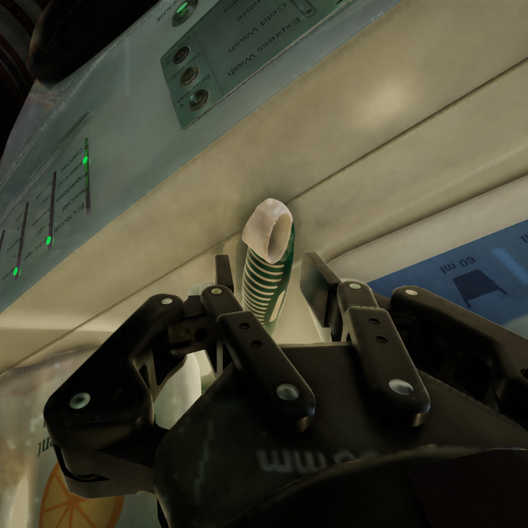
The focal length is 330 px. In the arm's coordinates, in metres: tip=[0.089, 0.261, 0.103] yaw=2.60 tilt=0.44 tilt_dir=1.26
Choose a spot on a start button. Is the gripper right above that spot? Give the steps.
Start button: pixel (190, 5)
Where the gripper would land: (260, 256)
Offset right in the picture ≈ -0.023 m
Offset up in the picture ≈ 0.091 m
Picture right, in the arm's axes = (cos(yaw), sin(yaw)) = (cos(2.60), sin(2.60)) = (-0.857, 0.516)
Picture up, in the arm's axes = (-sin(yaw), cos(yaw)) = (-0.516, -0.857)
Move = offset right · picture right + offset up · picture up = -0.023 · (-0.857, 0.516) + 0.091 · (-0.516, -0.857) = (-0.027, -0.090) m
Goal = tip + move = (0.089, 0.261) + (-0.027, -0.090) = (0.062, 0.171) m
Distance to move = √((-0.027)² + (-0.090)²) = 0.094 m
Lined up (within 0.02 m)? 0.094 ≥ 0.02, so no
